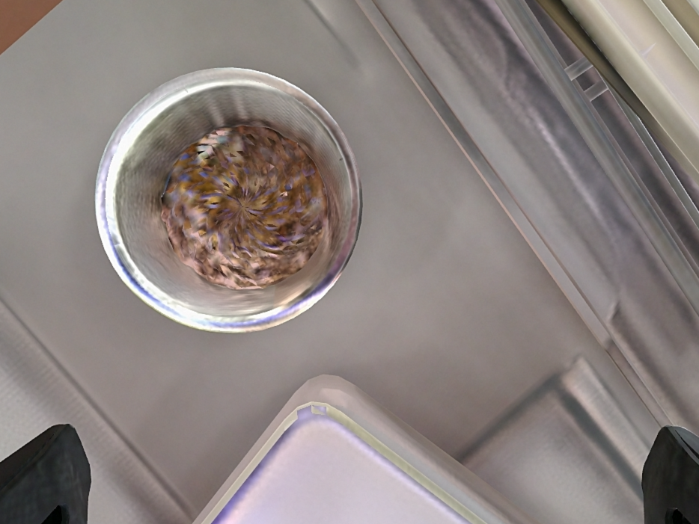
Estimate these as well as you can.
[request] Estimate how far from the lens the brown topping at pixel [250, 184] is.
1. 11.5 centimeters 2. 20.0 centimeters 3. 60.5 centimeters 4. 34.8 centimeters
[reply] 2.
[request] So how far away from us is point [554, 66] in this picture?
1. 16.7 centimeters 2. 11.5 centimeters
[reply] 1.
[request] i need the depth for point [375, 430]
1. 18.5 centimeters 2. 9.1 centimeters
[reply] 1.
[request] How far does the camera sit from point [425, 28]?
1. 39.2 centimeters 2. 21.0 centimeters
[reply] 2.
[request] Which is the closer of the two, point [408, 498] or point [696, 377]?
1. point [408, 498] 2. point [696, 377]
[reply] 1.
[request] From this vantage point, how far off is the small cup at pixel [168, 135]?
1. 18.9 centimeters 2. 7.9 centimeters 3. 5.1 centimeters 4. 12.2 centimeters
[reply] 1.
